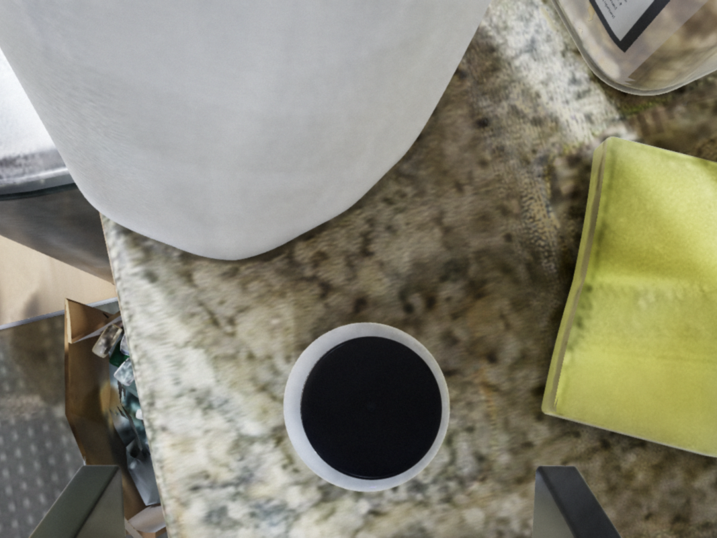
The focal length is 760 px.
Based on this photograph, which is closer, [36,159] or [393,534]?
[393,534]

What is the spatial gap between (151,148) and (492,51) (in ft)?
0.584

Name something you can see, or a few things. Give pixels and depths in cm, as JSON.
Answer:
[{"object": "yellow green sponge", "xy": [683, 313], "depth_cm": 30.0}]

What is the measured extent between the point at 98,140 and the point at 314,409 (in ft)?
0.337

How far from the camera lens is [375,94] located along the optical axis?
197 millimetres

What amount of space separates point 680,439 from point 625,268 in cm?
6.8

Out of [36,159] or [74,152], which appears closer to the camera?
[74,152]

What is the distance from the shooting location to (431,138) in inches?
12.90

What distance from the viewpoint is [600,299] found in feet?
0.978

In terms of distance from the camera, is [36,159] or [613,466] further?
[36,159]

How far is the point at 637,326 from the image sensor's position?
0.298 m

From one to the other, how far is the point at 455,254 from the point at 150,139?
0.150 meters

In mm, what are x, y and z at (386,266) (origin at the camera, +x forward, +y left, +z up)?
(318, -11, 1)

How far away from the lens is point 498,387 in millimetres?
312

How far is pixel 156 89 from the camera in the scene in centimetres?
18.3

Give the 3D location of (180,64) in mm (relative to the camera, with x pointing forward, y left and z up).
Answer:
(171, 40, 46)

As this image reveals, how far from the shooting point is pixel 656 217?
0.999 feet

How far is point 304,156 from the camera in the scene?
223 millimetres
